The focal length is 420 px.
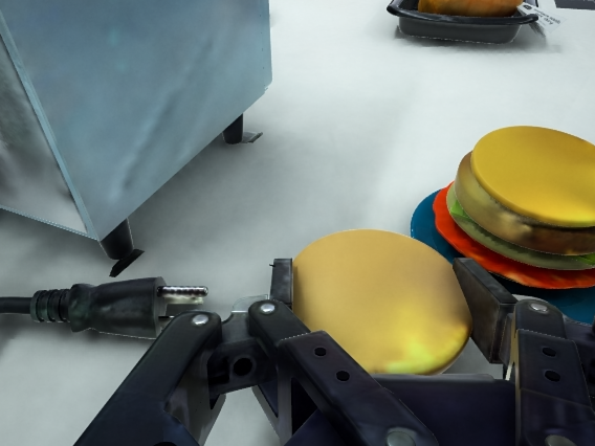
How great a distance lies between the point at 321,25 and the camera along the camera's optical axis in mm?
506

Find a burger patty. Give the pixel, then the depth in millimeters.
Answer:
(480, 199), 172 millimeters

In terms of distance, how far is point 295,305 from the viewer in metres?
0.15

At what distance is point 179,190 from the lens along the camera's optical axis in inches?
10.11

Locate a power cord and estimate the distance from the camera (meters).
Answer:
(142,313), 0.165 meters

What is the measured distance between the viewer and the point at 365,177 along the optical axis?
0.869 feet

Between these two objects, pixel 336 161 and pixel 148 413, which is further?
pixel 336 161

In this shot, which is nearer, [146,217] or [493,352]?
[493,352]

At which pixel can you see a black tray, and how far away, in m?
(411, 19), 0.449 m

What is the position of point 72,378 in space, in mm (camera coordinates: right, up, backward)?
(-89, -61, -163)

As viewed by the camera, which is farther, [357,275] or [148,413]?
[357,275]

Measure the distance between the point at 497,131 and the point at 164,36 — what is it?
159 mm

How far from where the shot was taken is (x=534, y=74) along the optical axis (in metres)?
0.38

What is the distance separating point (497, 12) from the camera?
1.377 feet

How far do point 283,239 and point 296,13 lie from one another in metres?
0.43

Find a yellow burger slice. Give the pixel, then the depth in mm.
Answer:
(509, 159), 182 mm

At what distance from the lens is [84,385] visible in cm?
16.1

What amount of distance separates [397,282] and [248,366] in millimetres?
68

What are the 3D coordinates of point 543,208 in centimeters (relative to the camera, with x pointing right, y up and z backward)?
(9.0, 0.5, -15.7)

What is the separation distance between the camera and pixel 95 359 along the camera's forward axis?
0.556 ft

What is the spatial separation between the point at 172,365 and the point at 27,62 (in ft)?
0.35
